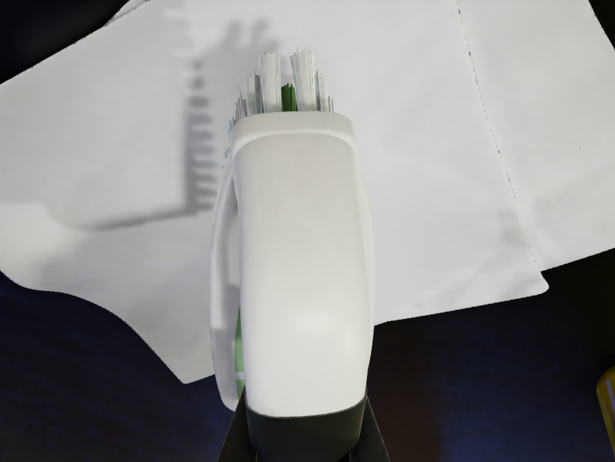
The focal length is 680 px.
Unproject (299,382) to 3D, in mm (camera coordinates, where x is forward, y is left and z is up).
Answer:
(101, 1, -23)

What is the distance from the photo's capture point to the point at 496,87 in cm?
18.4

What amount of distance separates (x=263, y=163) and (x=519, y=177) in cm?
12.6

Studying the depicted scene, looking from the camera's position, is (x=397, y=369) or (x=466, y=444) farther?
(x=466, y=444)

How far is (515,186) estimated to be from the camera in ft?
0.70

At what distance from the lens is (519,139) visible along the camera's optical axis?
0.647ft

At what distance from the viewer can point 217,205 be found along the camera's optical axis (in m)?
0.12

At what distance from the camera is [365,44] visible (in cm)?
17.5

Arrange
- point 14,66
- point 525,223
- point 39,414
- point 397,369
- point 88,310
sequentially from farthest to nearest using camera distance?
1. point 39,414
2. point 397,369
3. point 88,310
4. point 525,223
5. point 14,66

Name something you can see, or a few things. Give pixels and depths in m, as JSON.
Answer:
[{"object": "white scrub brush", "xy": [309, 351], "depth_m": 0.099}]

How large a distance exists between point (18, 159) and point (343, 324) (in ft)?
0.46

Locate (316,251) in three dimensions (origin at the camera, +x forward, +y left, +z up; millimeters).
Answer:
(99, -1, -3)

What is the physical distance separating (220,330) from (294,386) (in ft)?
0.18

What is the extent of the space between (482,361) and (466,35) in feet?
0.63

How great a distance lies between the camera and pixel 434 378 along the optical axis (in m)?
0.34

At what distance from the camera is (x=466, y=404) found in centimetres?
36.1

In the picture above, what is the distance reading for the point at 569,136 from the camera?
197 mm

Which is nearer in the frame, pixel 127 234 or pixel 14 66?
pixel 14 66
